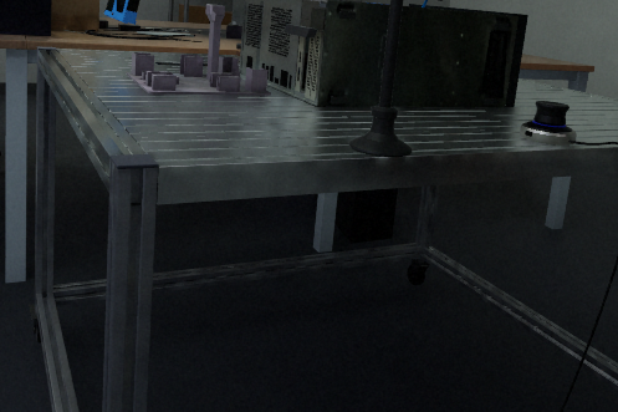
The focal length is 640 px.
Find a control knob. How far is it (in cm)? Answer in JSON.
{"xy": [548, 132], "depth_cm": 90.8}
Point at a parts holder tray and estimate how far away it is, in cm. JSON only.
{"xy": [256, 81], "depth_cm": 111.0}
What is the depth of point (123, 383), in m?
0.670
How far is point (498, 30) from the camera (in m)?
1.164
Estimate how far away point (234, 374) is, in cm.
157.6
